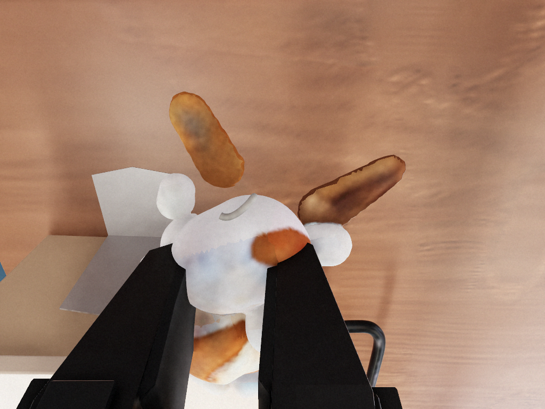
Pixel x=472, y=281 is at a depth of 23.8 centimetres.
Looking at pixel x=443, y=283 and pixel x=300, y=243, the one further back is pixel x=443, y=283.
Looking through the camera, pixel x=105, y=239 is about 21.6 centimetres away.
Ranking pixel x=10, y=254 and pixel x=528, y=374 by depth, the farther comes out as pixel x=528, y=374.
